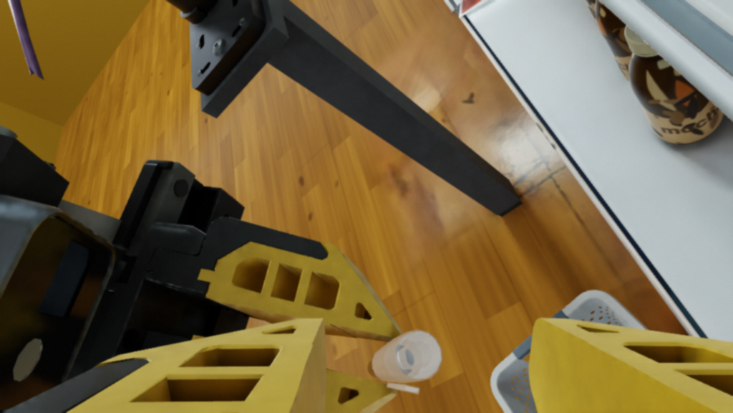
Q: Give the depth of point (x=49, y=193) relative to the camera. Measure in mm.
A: Around 108mm.
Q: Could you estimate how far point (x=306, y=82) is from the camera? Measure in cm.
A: Estimated at 41.6cm.
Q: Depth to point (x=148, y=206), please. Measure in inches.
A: About 6.3in from the camera.
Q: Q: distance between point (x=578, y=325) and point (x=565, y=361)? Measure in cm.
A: 0.8cm
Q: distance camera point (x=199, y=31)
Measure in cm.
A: Point (x=199, y=31) sits about 33.6cm away.
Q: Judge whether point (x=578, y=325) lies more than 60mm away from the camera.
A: Yep
